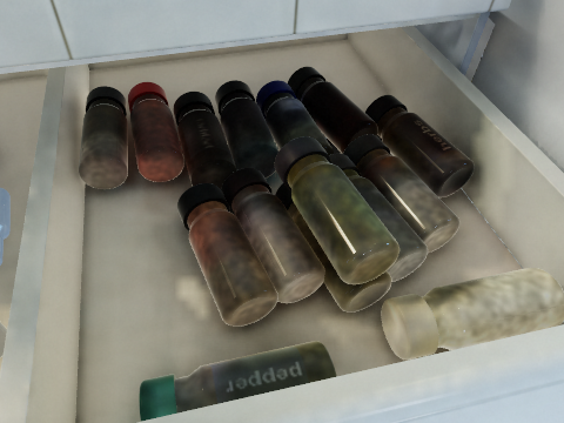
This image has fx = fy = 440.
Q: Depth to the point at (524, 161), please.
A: 13.4 inches
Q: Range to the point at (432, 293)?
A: 11.9 inches
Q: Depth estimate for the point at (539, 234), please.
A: 13.4 inches
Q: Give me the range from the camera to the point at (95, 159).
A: 14.4 inches
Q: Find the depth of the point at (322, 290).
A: 13.3 inches
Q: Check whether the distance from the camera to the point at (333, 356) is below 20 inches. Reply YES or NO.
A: YES
